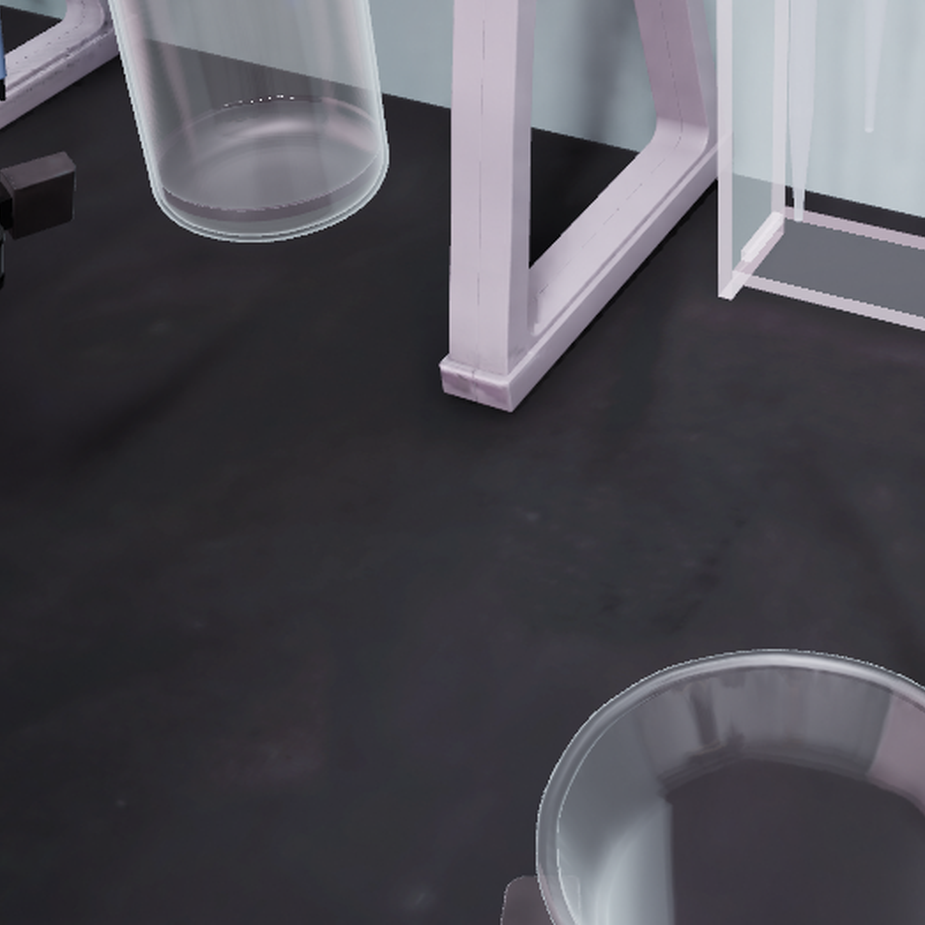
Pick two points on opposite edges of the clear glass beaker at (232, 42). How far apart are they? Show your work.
True size ≈ 8.6 cm
Edge pixels: (123, 70), (369, 9)
Apparent size = √((369 − 123)² + (70 − 9)²) = 253 px
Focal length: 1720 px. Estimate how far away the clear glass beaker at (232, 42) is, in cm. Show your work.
Distance = focal length × true size / apparent size = 1720 × 8.6 / 253 = 58.5 cm
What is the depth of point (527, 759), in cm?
42.3
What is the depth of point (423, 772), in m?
0.421
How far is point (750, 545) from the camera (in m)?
0.481
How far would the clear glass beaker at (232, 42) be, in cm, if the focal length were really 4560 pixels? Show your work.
Distance = focal length × true size / apparent size = 4560 × 8.6 / 253 = 155.0 cm
